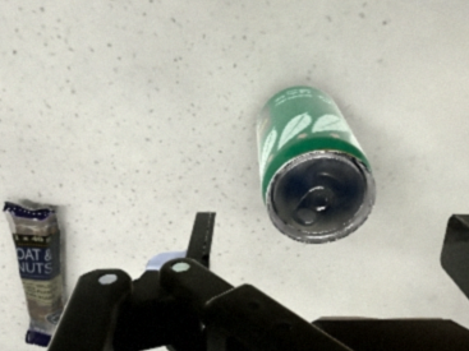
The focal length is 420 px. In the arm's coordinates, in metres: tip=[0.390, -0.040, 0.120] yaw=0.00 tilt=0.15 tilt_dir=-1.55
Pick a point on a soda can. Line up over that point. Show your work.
Soda can: at (318, 190)
Spot straight below the gripper: (310, 176)
Error right in the picture ≈ 0.004 m
Error up in the picture ≈ -0.008 m
Picture right, in the arm's axes = (cos(yaw), sin(yaw)) = (cos(0.00), sin(0.00)) = (1.000, 0.000)
Picture up, in the arm's axes = (-sin(yaw), cos(yaw)) = (0.000, 1.000)
Move = error right * picture right + error up * picture up = 0.004 * (1.000, 0.000) + (-0.008) * (0.000, 1.000) = (0.004, -0.008) m
New position = tip + move = (0.390, -0.040) + (0.004, -0.008) = (0.394, -0.048) m
Distance to move = sqrt(0.004^2 + (-0.008)^2) = 0.009 m
Lined up before moving (within 0.02 m)? 0.009 < 0.02, so yes
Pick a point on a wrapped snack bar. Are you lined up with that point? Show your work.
Wrapped snack bar: at (40, 263)
Spot straight below the gripper: (310, 176)
Error right in the picture ≈ -0.195 m
Error up in the picture ≈ -0.123 m
Picture right, in the arm's axes = (cos(yaw), sin(yaw)) = (cos(0.00), sin(0.00)) = (1.000, 0.000)
Picture up, in the arm's axes = (-sin(yaw), cos(yaw)) = (0.000, 1.000)
Move = error right * picture right + error up * picture up = -0.195 * (1.000, 0.000) + (-0.123) * (0.000, 1.000) = (-0.195, -0.123) m
New position = tip + move = (0.390, -0.040) + (-0.195, -0.123) = (0.195, -0.163) m
Distance to move = sqrt((-0.195)^2 + (-0.123)^2) = 0.231 m
Lined up (within 0.02 m)? 0.231 >= 0.02, so no
